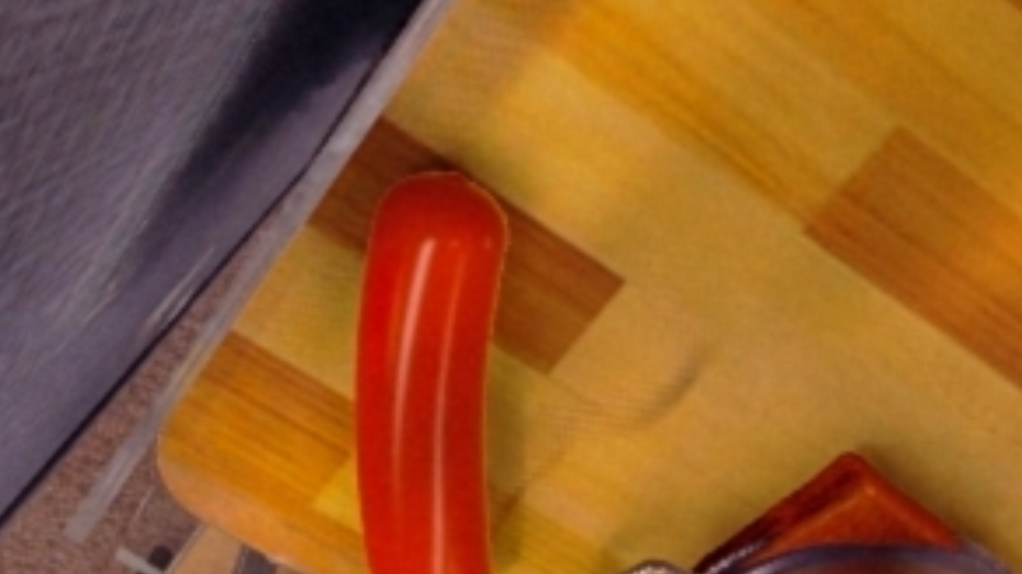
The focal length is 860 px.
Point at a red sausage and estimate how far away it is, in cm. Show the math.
Position in the image: (442, 467)
Edges: (353, 413), (485, 417)
Size in the image = √((485 − 353)² + (417 − 413)²) = 132 px
Actual size ≈ 2.6 cm
Distance from the camera = focal length × actual size / size in the image = 860 × 2.6 / 132 = 16.9 cm
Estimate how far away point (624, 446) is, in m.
0.20
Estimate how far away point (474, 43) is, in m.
0.17
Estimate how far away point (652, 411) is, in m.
0.20
